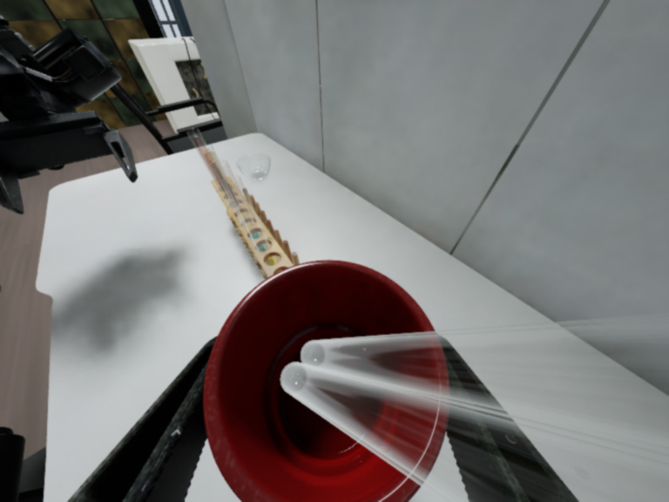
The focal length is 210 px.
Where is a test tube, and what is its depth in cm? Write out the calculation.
Pixel: (246, 206)
Edge pixels: (230, 175), (267, 250)
Apparent size = sqrt((267 - 230)^2 + (250 - 175)^2) = 84 px
Real size ≈ 10.4 cm
Distance = focal length * real size / apparent size = 210 * 10.4 / 84 = 26.0 cm
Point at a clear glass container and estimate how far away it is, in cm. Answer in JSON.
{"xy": [256, 161], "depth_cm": 59.3}
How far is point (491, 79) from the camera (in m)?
0.248
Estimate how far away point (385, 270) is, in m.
0.373
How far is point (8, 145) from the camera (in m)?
0.231
